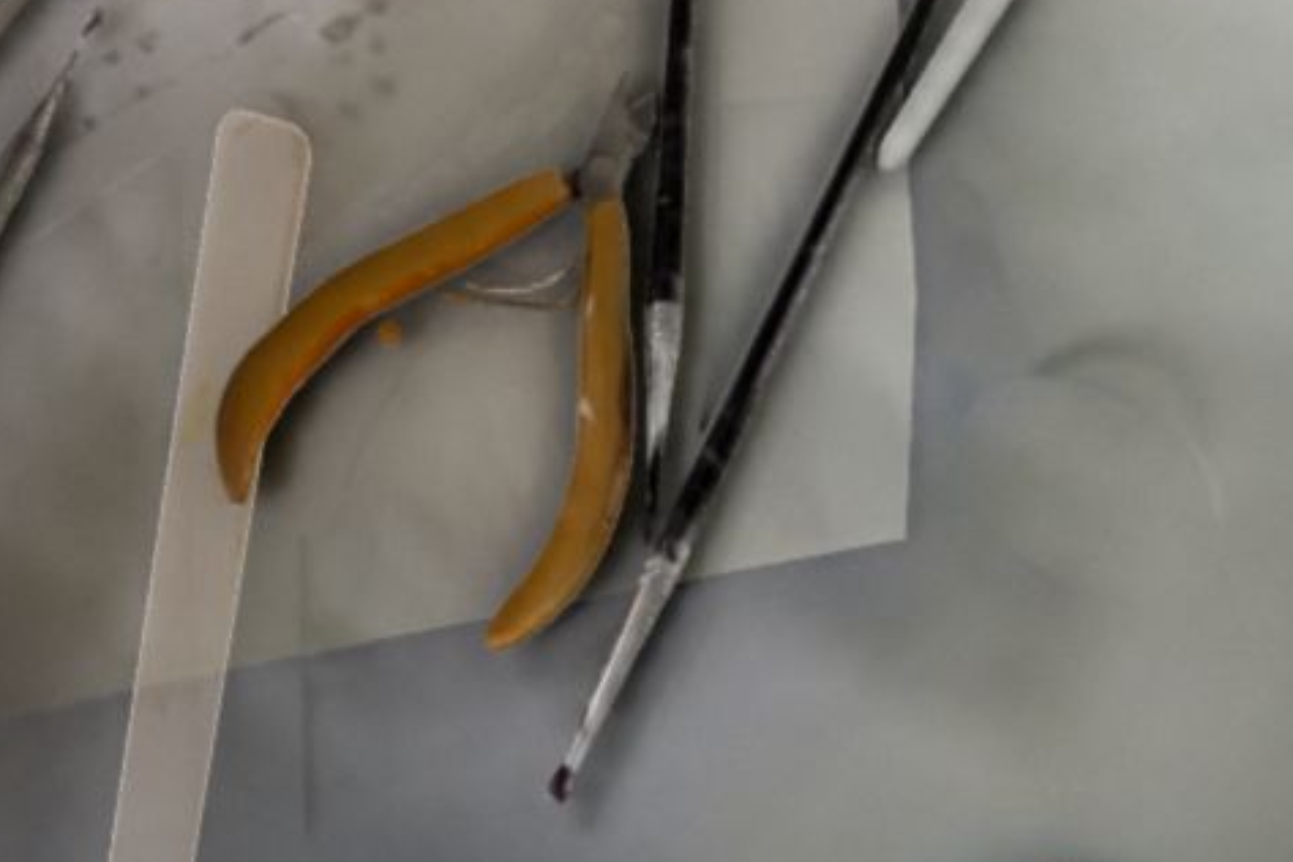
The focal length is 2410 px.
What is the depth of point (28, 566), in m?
0.414
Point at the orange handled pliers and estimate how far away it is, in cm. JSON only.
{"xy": [353, 298], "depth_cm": 42.3}
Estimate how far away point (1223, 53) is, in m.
0.457
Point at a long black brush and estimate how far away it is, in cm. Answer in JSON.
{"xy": [639, 612], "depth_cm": 40.3}
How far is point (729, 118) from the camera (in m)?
0.451
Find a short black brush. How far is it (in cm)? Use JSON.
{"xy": [656, 317], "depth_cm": 42.6}
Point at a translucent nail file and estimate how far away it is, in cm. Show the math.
Location: (195, 680)
Edges: (160, 512), (247, 526)
Size in pixels = √((247 - 160)² + (526 - 512)²) = 88 px
Real size ≈ 1.5 cm
Depth = focal length × real size / size in pixels = 2410 × 1.5 / 88 = 41.1 cm
